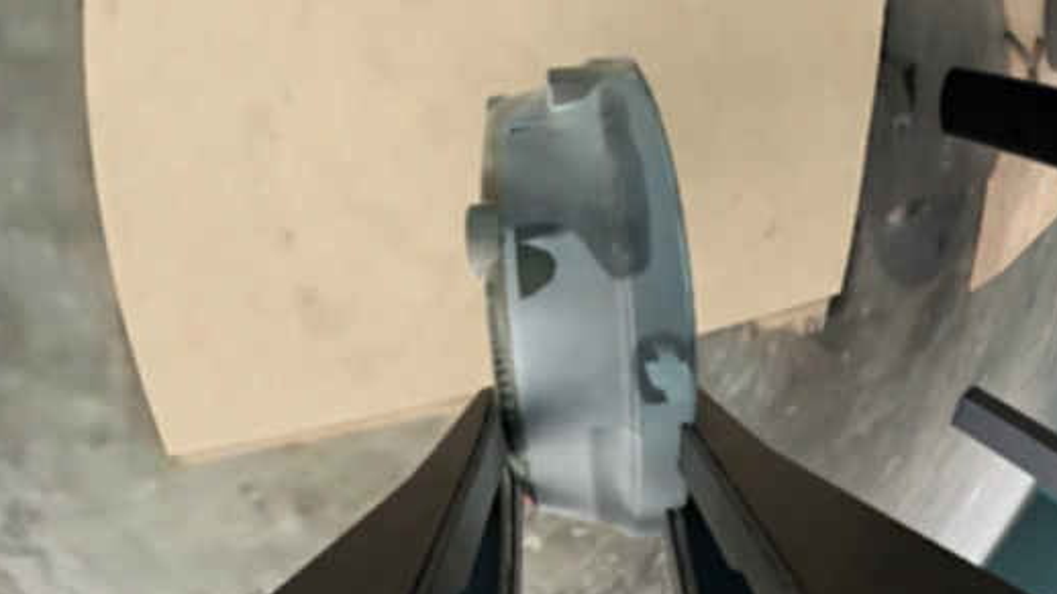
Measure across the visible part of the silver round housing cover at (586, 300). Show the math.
Actual span ≈ 3.1 cm
Edges: (485, 315), (693, 286)
Span in pixels = √((693 - 485)² + (315 - 286)²) = 210 px
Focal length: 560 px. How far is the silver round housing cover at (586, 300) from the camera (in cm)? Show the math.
Depth = focal length × actual span / span in pixels = 560 × 3.1 / 210 = 8.3 cm
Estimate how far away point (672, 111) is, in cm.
20.1
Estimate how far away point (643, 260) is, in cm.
7.6
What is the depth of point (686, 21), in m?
0.189
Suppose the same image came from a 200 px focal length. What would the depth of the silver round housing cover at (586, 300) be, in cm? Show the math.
Depth = focal length × actual span / span in pixels = 200 × 3.1 / 210 = 3.0 cm
